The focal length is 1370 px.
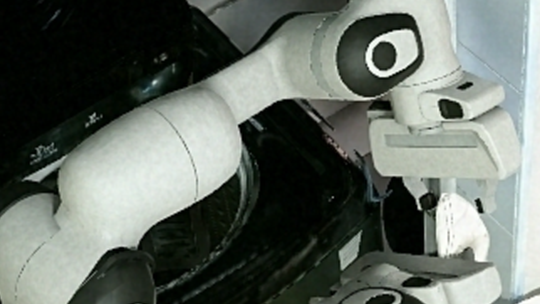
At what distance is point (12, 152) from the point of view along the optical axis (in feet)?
7.091

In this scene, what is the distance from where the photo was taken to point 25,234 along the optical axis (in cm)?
132.9

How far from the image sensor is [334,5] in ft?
9.972

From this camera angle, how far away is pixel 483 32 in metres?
1.726

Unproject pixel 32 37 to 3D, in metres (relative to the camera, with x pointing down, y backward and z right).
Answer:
(-0.170, -2.053, -0.353)

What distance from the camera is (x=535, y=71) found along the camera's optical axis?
5.550 feet

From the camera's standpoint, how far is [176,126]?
4.343ft

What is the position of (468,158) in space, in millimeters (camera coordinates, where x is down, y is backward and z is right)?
(7, -1526, 222)

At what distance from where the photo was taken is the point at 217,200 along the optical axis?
99.28 inches

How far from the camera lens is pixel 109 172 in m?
1.289

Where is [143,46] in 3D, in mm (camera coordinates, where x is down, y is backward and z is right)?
(-166, -2170, -199)

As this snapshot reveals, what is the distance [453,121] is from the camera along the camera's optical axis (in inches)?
59.48
